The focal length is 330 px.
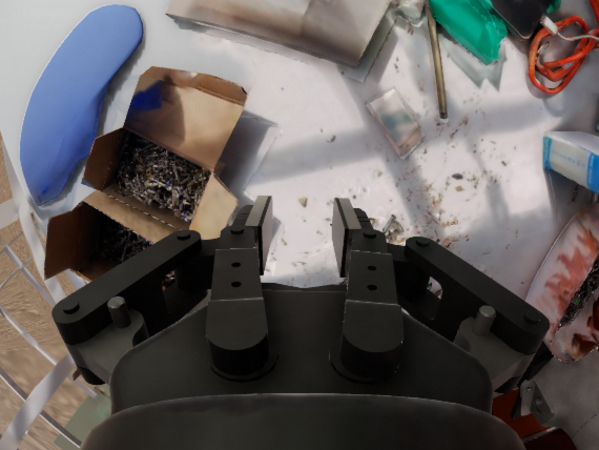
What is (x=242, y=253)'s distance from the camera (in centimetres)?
9.1

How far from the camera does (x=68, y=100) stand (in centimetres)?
23.1

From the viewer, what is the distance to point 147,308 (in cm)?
8.9

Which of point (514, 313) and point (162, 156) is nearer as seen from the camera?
point (514, 313)

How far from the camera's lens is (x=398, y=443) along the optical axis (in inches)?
0.90

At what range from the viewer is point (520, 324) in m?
0.068

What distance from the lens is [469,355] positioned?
63 mm

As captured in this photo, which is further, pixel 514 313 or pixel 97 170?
pixel 97 170

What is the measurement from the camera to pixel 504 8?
0.636ft

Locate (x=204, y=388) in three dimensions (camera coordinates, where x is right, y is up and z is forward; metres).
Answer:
(-0.018, -0.031, 0.055)

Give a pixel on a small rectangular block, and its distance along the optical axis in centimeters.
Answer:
[389, 118], 25.3 centimeters

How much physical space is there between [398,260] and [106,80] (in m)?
0.269

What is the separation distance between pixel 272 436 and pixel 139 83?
245 millimetres

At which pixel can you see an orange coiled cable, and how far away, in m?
(574, 20), 0.192 m

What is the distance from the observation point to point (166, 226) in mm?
266

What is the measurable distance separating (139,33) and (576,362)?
0.725 m

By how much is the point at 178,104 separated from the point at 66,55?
14.0cm

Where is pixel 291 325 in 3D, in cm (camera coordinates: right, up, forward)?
(-0.2, -2.3, 7.3)

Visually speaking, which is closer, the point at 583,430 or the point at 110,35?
the point at 110,35
